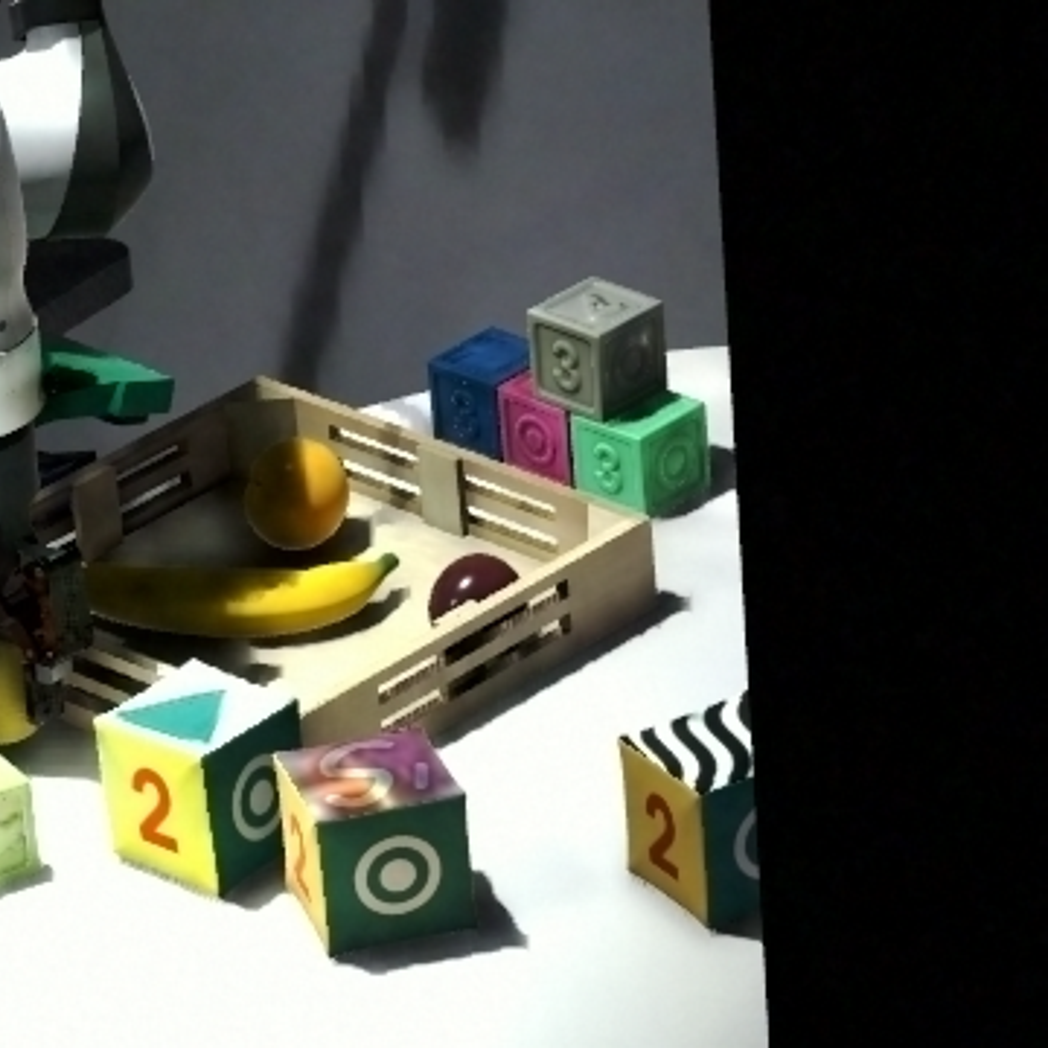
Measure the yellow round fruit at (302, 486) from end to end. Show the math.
Physical span ≈ 5.9 cm
Endpoints: (257, 532), (334, 455)
Span in pixels = sqrt((334 - 257)^2 + (532 - 455)^2) = 109 px
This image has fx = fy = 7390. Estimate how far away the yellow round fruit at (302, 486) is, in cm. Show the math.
Depth = focal length * physical span / span in pixels = 7390 * 5.9 / 109 = 400.0 cm
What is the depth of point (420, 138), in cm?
499.9
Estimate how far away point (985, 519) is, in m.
2.301
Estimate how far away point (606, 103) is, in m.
4.843
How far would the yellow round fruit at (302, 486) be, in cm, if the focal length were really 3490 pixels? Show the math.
Depth = focal length * physical span / span in pixels = 3490 * 5.9 / 109 = 188.9 cm
